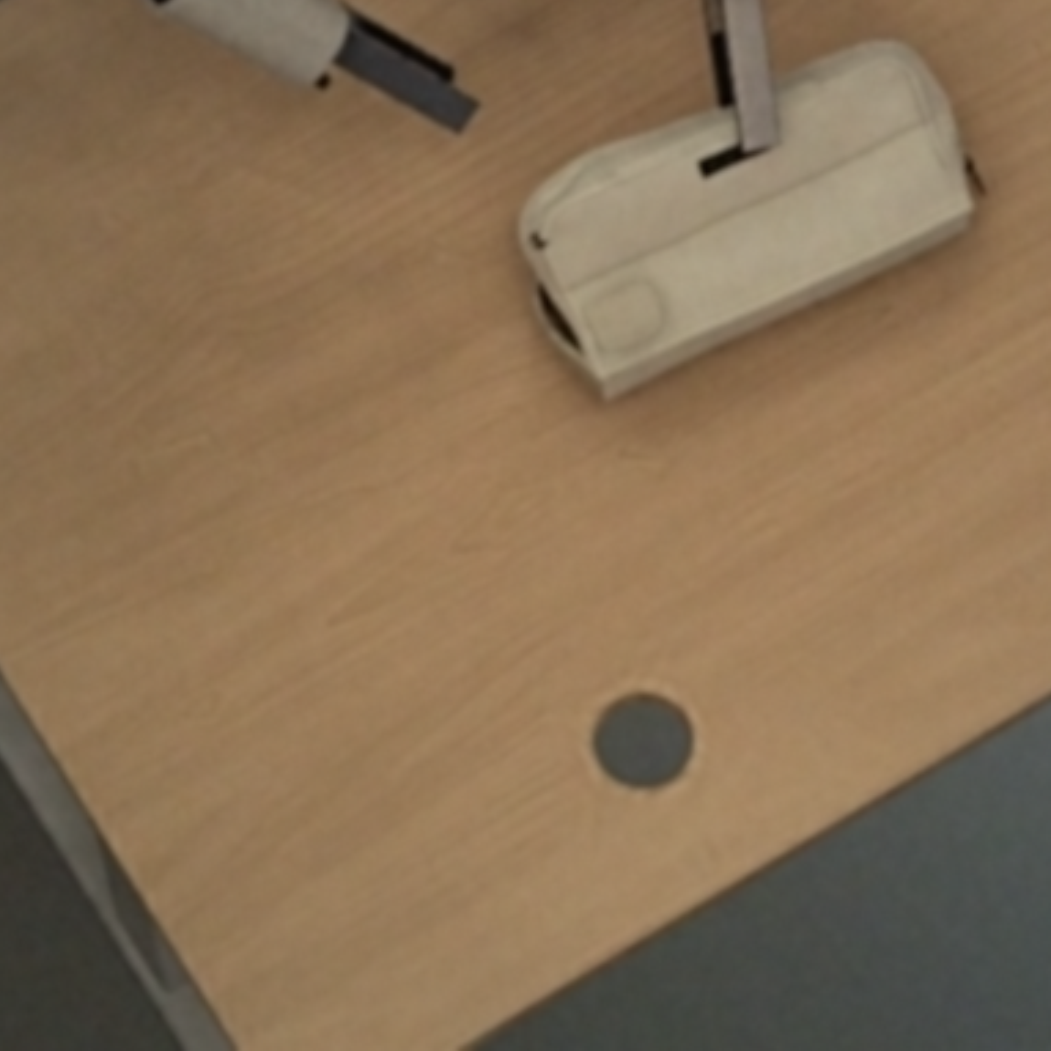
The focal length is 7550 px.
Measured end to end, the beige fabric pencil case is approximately 23 centimeters.
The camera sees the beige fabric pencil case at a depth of 373 centimeters.
